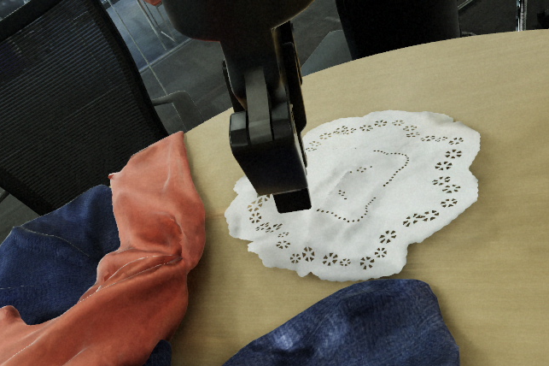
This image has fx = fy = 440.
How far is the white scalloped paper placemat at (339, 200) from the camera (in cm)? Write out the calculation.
True size: about 22.6 cm
Edge pixels: (227, 222), (474, 176)
Size in pixels = sqrt((474 - 227)^2 + (222 - 176)^2) = 251 px
Distance = focal length * true size / size in pixels = 440 * 22.6 / 251 = 39.6 cm
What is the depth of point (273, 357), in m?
0.330
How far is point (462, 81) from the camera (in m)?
0.474
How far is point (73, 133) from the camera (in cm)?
105.3
